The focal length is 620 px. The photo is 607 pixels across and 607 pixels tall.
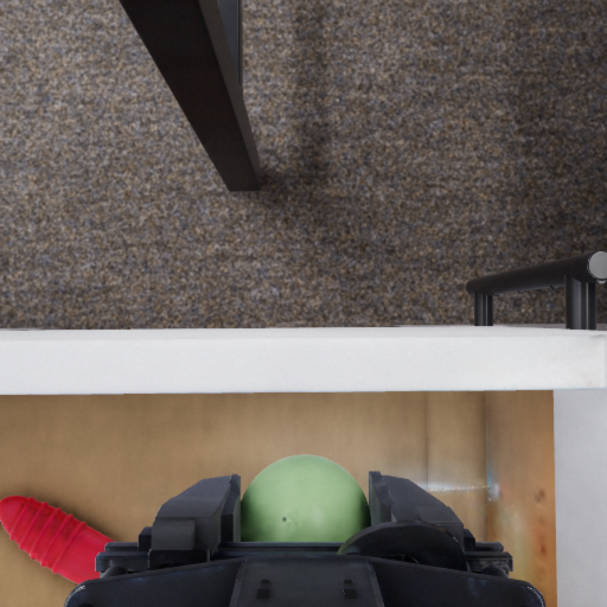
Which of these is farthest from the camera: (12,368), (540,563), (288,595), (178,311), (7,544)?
(178,311)

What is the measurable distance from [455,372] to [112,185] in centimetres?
59.6

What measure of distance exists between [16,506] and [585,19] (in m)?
0.73

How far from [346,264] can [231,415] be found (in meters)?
0.44

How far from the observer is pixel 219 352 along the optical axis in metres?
0.15

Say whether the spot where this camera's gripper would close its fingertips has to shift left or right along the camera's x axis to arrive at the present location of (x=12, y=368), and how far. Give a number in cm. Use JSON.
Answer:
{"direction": "left", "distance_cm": 7.4}

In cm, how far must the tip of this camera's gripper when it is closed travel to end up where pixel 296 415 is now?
5.8

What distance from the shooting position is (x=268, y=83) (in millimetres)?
680

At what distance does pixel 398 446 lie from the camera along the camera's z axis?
0.815 ft

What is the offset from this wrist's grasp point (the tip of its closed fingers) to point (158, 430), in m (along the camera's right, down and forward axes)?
(-0.058, -0.015, 0.050)

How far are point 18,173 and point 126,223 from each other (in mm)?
131

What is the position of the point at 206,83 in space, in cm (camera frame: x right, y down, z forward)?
(-5.7, -13.0, 36.4)

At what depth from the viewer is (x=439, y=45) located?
681mm

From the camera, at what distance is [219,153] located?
1.703 feet

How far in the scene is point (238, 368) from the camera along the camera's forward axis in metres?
0.15

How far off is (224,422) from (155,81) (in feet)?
1.77

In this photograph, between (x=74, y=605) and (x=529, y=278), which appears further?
(x=529, y=278)

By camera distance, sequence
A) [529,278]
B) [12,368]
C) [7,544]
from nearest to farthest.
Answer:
[12,368] < [7,544] < [529,278]

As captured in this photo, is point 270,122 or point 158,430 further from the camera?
point 270,122

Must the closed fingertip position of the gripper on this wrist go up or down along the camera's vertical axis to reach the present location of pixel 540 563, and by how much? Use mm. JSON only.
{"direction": "down", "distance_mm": 24}

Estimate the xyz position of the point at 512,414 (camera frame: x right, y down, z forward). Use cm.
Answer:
(7.7, 4.1, 22.7)

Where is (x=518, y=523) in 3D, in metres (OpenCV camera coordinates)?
(0.078, 0.080, 0.224)

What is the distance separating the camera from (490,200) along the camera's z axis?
0.68m

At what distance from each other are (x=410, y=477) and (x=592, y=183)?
549 mm

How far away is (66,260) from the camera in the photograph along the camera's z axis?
0.68 meters

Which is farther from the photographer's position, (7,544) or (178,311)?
(178,311)

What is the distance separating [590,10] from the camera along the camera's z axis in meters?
0.68
